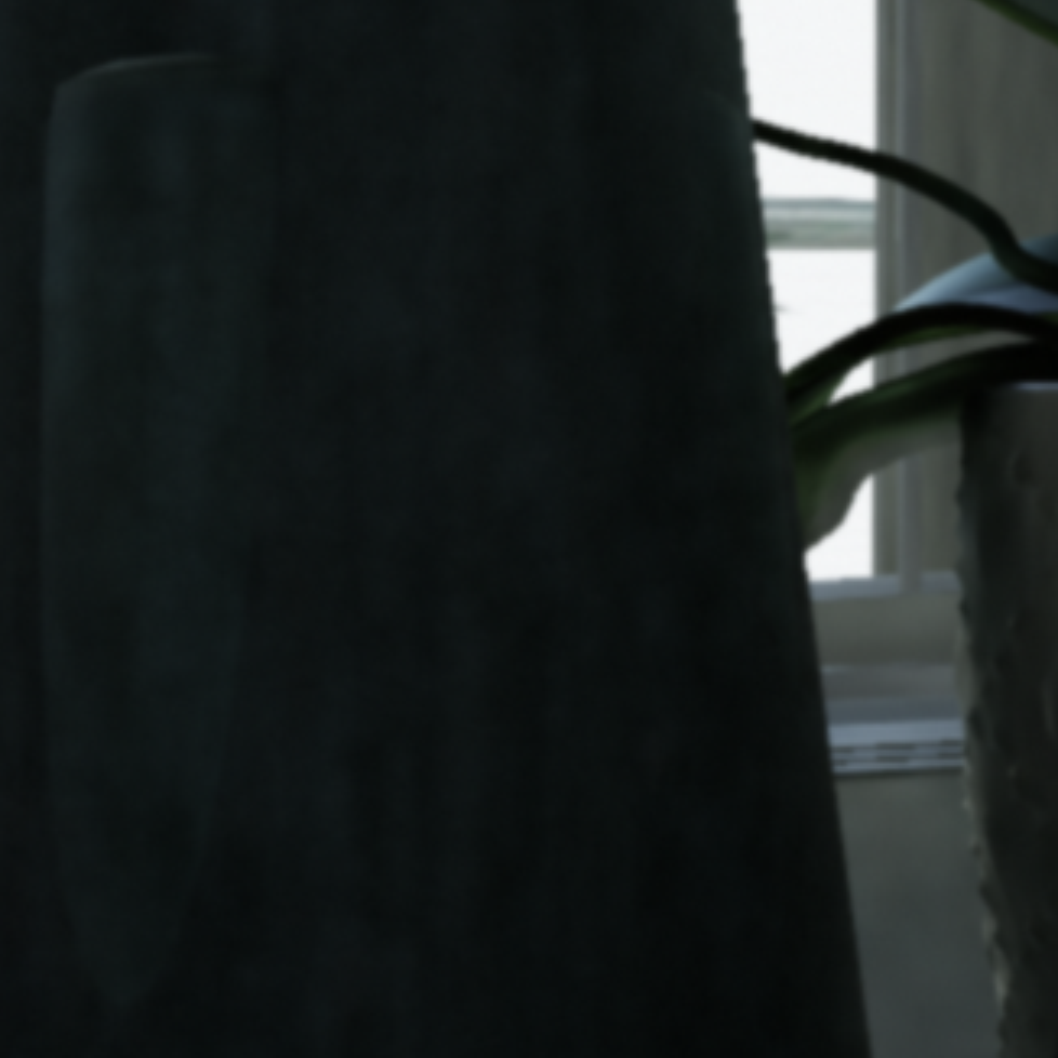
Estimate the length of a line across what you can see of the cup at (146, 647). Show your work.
Actual size ≈ 5.7 cm
Opposite edges: (136, 999), (163, 55)
Size in the image = √((163 - 136)² + (999 - 55)²) = 944 px
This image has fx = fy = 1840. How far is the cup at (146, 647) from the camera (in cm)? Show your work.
Depth = focal length × actual size / size in the image = 1840 × 5.7 / 944 = 11.1 cm
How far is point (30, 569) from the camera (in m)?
0.117
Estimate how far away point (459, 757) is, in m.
0.110
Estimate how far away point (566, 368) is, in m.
0.113
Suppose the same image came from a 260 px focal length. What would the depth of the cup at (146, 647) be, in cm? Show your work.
Depth = focal length × actual size / size in the image = 260 × 5.7 / 944 = 1.6 cm
